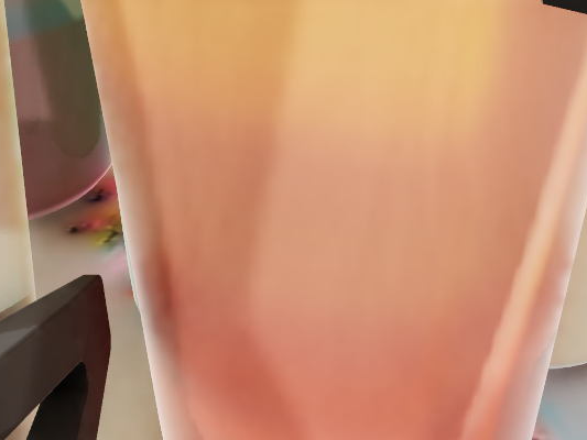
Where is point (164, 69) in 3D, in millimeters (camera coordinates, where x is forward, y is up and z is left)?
(93, 17, 14)

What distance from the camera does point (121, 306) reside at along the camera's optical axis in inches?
8.76

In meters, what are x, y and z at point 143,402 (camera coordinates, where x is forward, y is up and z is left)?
(0.195, -0.042, 0.035)

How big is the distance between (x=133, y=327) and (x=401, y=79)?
14.7 cm

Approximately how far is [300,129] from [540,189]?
0.03 m

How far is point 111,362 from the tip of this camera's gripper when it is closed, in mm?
93

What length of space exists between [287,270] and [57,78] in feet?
0.49

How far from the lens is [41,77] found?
8.98 inches

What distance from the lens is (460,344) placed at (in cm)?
11.0

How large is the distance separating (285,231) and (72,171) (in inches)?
6.48

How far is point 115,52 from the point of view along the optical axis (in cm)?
9.9

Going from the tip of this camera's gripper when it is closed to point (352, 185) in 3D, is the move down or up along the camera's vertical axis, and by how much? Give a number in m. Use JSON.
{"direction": "up", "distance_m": 0.018}

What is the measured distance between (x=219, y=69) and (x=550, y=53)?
35mm

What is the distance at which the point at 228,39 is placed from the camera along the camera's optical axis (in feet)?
0.29

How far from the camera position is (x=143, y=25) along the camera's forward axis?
3.61 inches

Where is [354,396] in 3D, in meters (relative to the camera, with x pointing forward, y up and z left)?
(0.112, -0.024, -0.008)

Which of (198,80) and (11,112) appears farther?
(11,112)

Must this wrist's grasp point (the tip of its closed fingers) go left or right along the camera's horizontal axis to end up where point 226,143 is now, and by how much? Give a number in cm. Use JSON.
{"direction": "left", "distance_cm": 2.0}

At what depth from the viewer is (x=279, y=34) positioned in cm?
8.6

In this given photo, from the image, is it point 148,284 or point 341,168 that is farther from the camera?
point 148,284

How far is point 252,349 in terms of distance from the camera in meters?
0.11

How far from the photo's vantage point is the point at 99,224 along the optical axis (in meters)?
0.25

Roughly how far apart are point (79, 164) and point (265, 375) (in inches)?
6.09

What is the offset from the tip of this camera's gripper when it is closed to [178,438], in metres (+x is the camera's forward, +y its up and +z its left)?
(0.005, -0.022, 0.031)

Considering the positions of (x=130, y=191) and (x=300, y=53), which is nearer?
(x=300, y=53)
